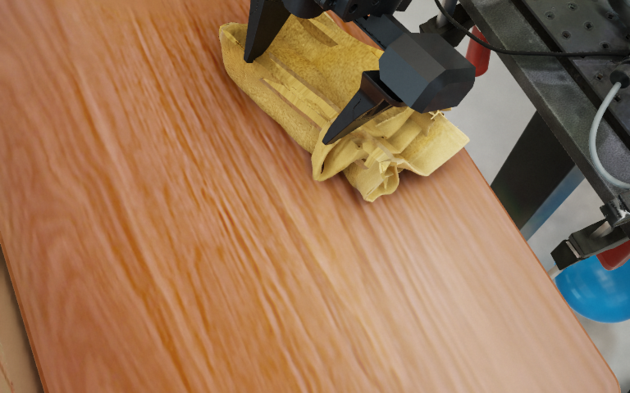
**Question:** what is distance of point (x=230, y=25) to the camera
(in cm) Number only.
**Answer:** 46.5

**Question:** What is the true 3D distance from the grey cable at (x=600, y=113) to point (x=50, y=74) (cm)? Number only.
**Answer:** 44.1

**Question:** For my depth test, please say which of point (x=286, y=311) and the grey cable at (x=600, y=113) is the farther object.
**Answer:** grey cable at (x=600, y=113)

